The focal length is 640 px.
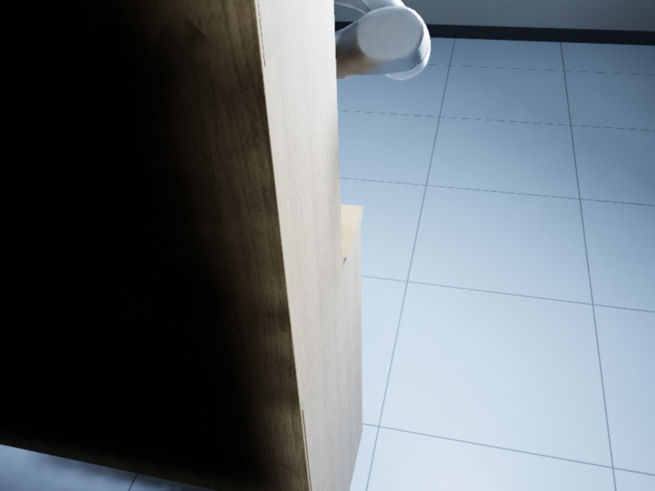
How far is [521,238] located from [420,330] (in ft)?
1.994

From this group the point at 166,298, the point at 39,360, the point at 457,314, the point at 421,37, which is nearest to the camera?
the point at 166,298

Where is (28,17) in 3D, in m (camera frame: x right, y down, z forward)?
(-0.293, -0.224, 0.615)

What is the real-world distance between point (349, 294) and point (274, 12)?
72.8 centimetres

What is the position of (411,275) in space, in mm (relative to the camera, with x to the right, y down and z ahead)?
(294, 106, 2233)

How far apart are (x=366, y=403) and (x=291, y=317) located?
108.6 cm

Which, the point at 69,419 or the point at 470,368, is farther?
the point at 470,368

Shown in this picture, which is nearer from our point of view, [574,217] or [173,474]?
[173,474]

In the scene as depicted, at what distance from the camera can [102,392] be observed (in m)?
1.022

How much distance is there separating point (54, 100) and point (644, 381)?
1.764 meters

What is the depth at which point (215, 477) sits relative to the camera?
1114mm

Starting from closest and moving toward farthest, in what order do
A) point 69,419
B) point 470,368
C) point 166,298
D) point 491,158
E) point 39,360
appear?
point 166,298, point 39,360, point 69,419, point 470,368, point 491,158

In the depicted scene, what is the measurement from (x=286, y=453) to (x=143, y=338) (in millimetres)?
298

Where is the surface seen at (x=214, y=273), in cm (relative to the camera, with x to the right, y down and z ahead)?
(-14.0, 3.5, 78.5)

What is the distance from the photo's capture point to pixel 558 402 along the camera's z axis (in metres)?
1.803

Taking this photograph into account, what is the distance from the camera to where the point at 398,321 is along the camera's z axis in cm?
206.4

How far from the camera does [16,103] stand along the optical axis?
68.6 centimetres

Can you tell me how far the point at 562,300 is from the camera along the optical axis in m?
2.111

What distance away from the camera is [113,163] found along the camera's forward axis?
2.324ft

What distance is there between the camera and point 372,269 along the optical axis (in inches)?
89.21

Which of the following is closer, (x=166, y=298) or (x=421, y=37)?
(x=166, y=298)

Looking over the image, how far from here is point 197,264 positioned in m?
0.781

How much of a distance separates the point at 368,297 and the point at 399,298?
105 mm
